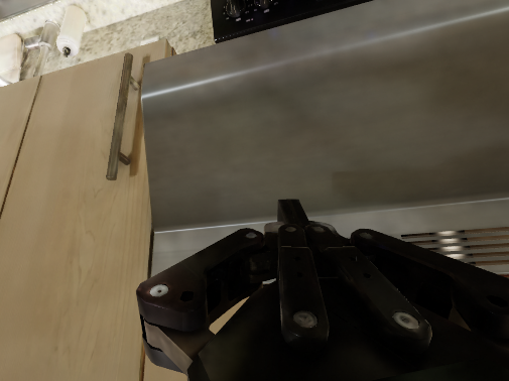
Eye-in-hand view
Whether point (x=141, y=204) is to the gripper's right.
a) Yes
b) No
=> b
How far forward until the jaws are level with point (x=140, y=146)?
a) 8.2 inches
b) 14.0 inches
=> a
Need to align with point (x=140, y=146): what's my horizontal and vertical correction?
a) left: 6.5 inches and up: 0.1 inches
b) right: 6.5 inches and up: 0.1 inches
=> a
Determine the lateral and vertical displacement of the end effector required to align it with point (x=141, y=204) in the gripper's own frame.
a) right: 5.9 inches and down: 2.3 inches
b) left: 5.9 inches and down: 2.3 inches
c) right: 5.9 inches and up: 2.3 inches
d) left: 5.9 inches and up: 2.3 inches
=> b
